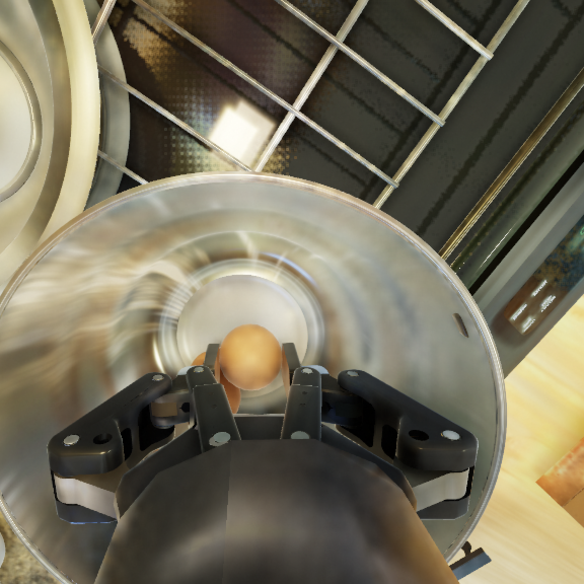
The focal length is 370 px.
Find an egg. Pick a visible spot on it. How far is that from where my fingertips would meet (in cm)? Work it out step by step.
Where the fingertips would meet: pixel (250, 360), depth ≈ 21.2 cm
Egg: pixel (242, 348), depth ≈ 19.5 cm
Forward = object depth − fingertip depth = 19.5 − 21.2 = -1.7 cm
Right of the fingertips ≈ -0.5 cm
Down from the fingertips ≈ -0.9 cm
Distance = √(forward² + right² + down²) = √((-1.7)² + (-0.5)² + (-0.9)²) = 2.0 cm
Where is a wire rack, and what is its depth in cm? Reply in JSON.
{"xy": [481, 64], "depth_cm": 21.8}
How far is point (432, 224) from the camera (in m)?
0.26
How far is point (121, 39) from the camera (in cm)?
23.4
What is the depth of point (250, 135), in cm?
24.8
